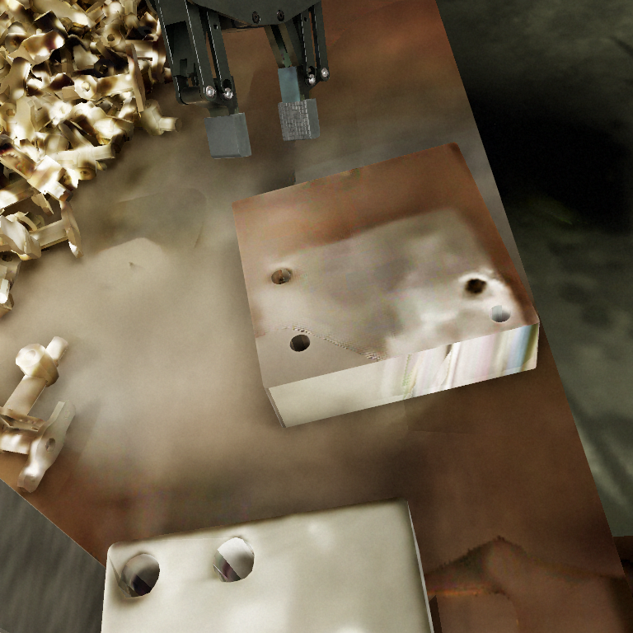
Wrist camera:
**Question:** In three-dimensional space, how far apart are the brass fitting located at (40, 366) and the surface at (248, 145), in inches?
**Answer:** approx. 5.6 in

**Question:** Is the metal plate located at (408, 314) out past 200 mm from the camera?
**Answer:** yes

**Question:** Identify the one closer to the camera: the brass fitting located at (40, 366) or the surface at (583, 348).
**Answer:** the brass fitting located at (40, 366)

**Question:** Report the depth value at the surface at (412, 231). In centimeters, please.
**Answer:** approx. 33.3 cm

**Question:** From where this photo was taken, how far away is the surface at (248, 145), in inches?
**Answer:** approx. 12.7 in

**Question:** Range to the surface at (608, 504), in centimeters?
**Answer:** approx. 106.5 cm

